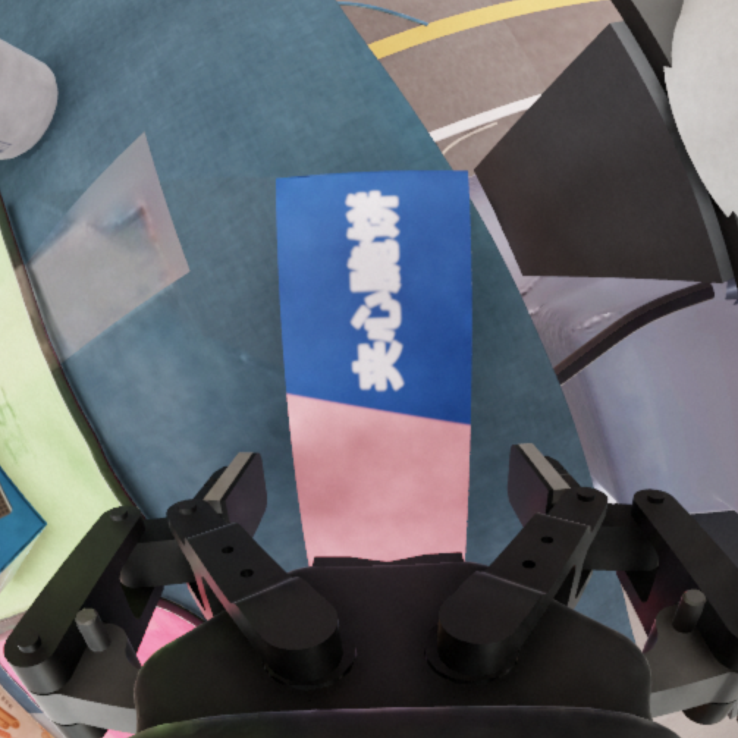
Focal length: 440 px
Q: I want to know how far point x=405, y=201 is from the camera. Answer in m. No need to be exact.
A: 0.11 m.
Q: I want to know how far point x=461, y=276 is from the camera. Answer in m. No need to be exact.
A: 0.12 m.
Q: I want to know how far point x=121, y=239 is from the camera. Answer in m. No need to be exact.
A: 0.16 m.
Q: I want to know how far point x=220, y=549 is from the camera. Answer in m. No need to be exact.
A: 0.08 m.
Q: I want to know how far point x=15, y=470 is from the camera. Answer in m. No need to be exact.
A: 0.19 m.
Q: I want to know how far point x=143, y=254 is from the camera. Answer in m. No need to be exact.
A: 0.17 m.
